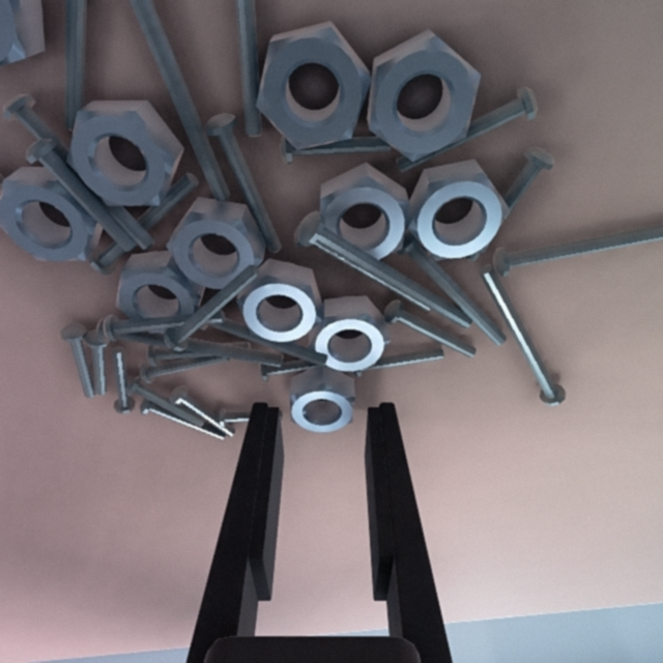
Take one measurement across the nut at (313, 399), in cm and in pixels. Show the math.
Actual size ~ 1.8 cm
Edges: (290, 399), (355, 399)
Apparent size = 355 - 290 = 65 px
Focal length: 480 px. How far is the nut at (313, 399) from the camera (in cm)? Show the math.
Distance from the camera = focal length * actual size / apparent size = 480 * 1.8 / 65 = 13.3 cm
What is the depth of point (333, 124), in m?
0.086
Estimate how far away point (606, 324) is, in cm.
12.7
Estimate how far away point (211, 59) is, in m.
0.088
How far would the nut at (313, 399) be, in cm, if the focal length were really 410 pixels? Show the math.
Distance from the camera = focal length * actual size / apparent size = 410 * 1.8 / 65 = 11.4 cm
